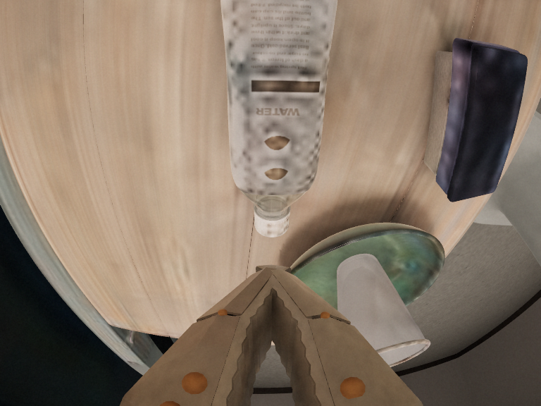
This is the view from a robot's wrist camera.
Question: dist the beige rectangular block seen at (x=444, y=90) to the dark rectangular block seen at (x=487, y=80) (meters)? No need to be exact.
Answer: Looks like 0.04 m.

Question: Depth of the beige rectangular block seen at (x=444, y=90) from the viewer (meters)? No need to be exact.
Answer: Around 0.15 m.

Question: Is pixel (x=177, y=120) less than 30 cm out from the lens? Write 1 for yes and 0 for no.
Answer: 1

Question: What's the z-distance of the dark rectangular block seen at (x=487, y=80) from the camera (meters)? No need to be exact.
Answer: 0.11 m from the camera.

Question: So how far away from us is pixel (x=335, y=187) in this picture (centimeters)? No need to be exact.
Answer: Roughly 23 cm from the viewpoint.

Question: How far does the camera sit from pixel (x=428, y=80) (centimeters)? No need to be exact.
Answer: Pixel (x=428, y=80) sits about 16 cm away.

